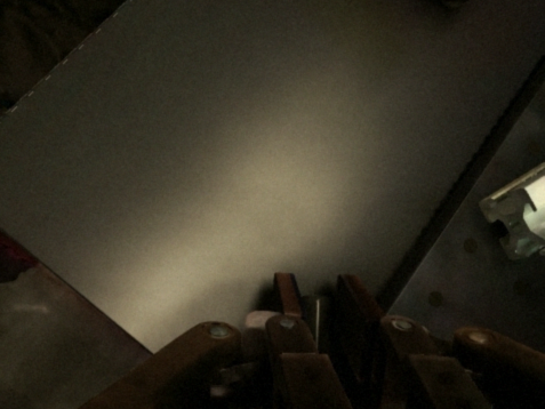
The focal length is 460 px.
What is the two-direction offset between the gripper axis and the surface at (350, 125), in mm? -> right 20 mm, then up 60 mm
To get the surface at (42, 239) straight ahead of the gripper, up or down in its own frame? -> up
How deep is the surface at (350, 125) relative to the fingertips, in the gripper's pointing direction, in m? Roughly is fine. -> about 0.04 m
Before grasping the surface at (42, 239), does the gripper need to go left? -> yes
